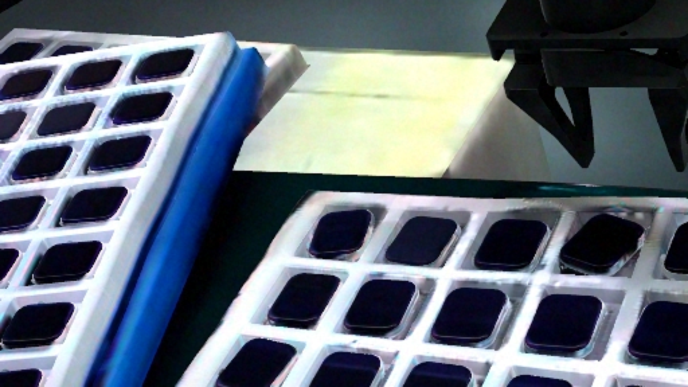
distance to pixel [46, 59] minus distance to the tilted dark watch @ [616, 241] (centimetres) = 34.2
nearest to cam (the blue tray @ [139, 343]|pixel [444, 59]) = blue tray @ [139, 343]
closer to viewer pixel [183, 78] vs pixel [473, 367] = pixel [473, 367]
